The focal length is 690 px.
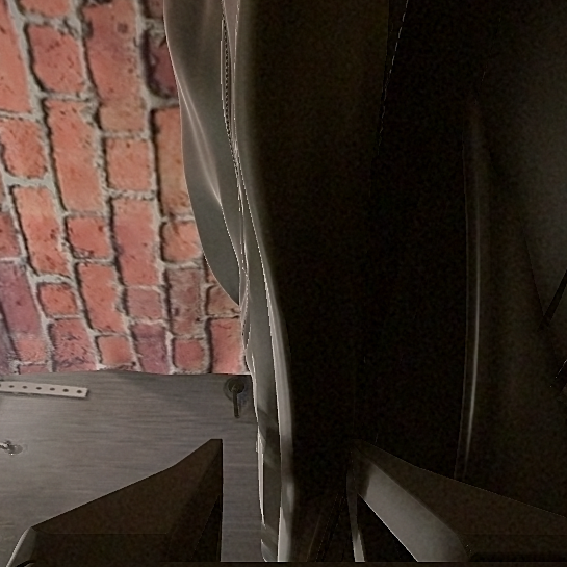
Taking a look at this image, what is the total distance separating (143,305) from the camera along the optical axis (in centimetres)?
116.5

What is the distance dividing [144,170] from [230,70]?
0.65 metres

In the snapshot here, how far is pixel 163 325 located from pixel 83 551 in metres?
1.16

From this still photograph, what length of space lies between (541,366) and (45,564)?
0.09 meters

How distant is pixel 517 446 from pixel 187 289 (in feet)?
3.40

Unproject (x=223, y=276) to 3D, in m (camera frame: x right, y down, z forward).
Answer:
(-0.046, -0.006, 0.524)

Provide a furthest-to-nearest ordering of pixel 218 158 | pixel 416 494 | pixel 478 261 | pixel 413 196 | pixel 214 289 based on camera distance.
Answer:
pixel 214 289
pixel 218 158
pixel 413 196
pixel 478 261
pixel 416 494

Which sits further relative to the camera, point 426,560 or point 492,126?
point 492,126

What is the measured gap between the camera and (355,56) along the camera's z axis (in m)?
0.12

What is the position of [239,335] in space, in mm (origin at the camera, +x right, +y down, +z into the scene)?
(-82, 97, 1276)

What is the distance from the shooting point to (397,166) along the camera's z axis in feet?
0.49

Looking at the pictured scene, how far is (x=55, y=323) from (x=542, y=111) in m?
1.17

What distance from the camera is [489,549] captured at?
8.1cm

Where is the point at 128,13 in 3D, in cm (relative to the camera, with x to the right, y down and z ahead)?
(-17.5, -30.5, 77.6)

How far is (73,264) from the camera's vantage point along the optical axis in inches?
42.10

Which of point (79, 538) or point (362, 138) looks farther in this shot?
point (362, 138)

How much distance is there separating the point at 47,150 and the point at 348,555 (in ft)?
2.72

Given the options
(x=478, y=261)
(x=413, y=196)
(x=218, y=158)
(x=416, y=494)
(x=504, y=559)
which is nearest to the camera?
(x=504, y=559)

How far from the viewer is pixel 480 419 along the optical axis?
0.13 metres

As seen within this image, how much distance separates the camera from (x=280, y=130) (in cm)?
12.3

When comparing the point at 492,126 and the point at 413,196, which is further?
the point at 413,196

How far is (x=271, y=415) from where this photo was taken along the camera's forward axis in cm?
15.2

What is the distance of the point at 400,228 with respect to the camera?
153mm
